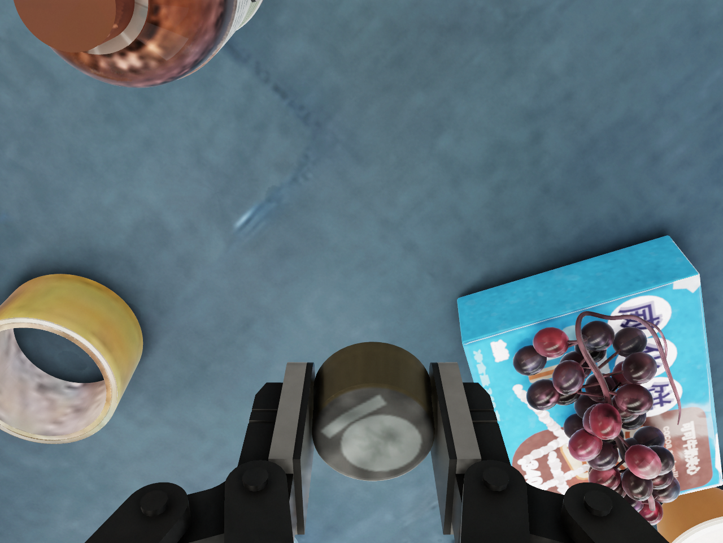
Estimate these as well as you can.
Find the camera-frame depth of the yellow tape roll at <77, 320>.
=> 0.374 m
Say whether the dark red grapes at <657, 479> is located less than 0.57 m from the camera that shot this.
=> Yes
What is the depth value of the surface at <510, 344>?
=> 0.377 m
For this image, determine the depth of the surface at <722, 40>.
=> 0.352 m
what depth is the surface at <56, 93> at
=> 0.360 m
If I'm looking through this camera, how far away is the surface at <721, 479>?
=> 0.426 m
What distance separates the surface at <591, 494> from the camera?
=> 0.122 m
